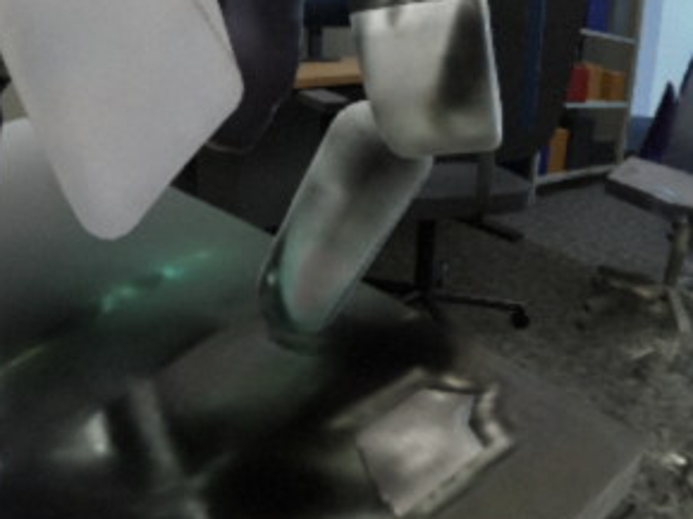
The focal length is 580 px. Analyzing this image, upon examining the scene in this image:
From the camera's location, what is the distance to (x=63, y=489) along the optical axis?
0.140m

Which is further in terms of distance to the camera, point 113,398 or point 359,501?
point 113,398

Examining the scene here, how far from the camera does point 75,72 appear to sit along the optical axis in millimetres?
62

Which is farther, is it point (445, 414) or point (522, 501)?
point (445, 414)

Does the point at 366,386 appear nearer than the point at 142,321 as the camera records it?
Yes

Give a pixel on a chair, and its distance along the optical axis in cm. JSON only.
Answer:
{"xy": [644, 185], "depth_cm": 151.4}

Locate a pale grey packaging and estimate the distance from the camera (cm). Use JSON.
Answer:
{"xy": [402, 462], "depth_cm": 14.5}

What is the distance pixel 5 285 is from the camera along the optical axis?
0.875 feet

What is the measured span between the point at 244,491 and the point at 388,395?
5.8cm

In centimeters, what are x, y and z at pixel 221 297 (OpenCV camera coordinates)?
(-5.3, 1.5, 24.4)

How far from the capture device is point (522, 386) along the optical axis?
0.182 m

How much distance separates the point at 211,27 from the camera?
0.246 ft

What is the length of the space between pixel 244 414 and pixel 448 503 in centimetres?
6.8

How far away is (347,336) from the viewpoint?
213mm

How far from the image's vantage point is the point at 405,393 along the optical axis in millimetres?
180

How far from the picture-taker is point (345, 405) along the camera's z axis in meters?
0.174

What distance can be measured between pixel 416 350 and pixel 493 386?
0.106 ft

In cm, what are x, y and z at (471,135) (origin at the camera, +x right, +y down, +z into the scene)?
(2.7, -2.8, 12.3)

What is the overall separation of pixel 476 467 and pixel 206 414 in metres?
0.083

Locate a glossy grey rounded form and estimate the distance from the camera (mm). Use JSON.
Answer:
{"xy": [302, 276], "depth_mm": 183}
